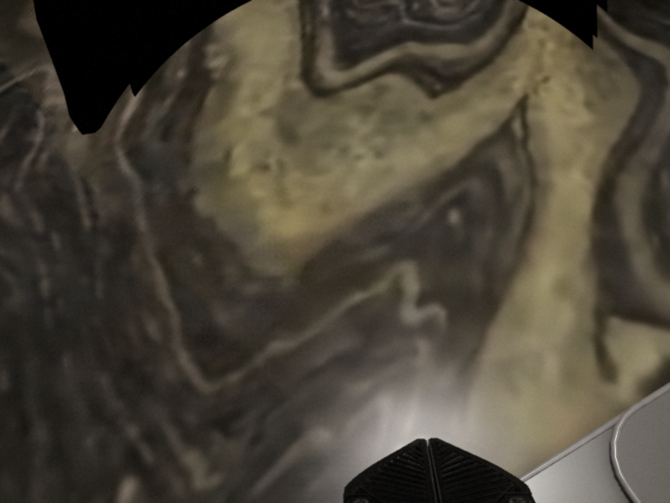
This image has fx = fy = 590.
* **forward distance from the fingertips along the tool axis to the spot at pixel x=119, y=161:** 3 inches
* **TCP correction for the spot at pixel x=134, y=388:** 4 inches left / 1 inch up
* **gripper centering move for the spot at pixel x=35, y=375:** 6 inches left / 1 inch up
* **the spot at pixel x=119, y=161 lateral offset from the jaws:** 6 inches left
* **Cam view up-or-down from the gripper's centerline for the spot at pixel x=119, y=161:** Up
